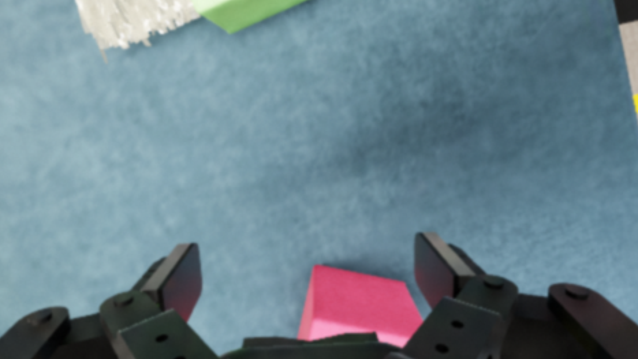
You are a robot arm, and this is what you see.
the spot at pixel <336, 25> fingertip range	15.8 centimeters
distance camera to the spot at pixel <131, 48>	24.8 centimeters
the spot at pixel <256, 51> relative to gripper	Left by 3.3 centimeters, up by 9.3 centimeters, forward by 11.4 centimeters
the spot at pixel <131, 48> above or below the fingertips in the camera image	Above
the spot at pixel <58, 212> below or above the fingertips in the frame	Above
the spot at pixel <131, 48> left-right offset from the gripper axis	Left by 11.7 centimeters
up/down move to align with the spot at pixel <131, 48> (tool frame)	Up by 9.5 centimeters
